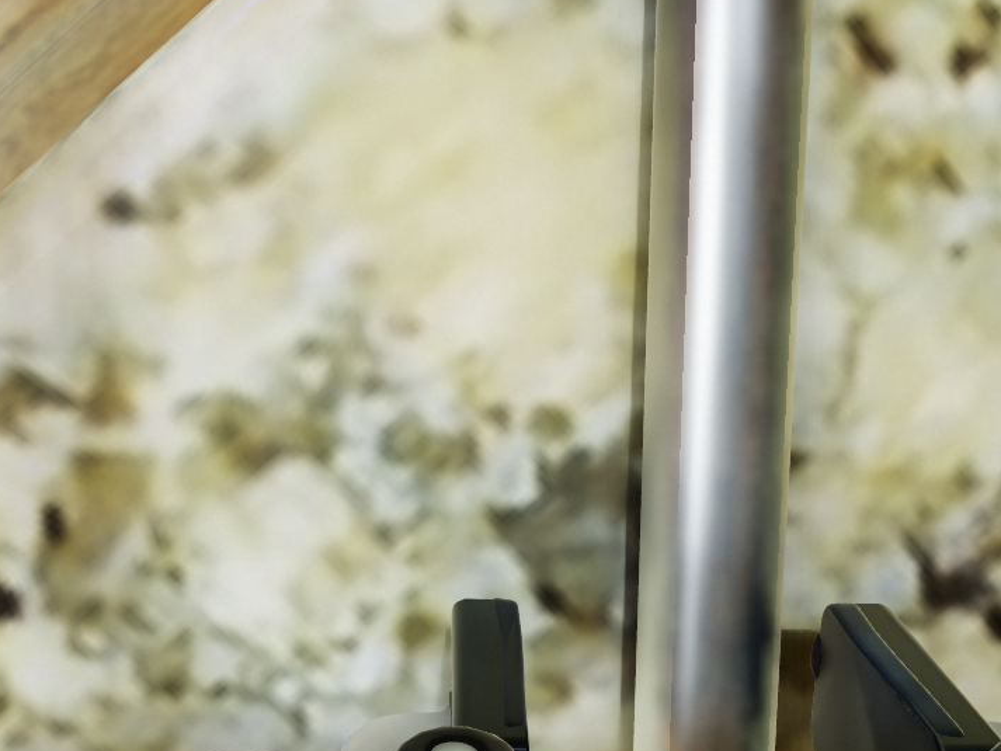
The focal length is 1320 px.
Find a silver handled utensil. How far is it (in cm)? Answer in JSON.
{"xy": [733, 525], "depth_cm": 15.8}
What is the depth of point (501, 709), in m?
0.14
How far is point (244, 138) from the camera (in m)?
0.16
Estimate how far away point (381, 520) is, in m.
0.18
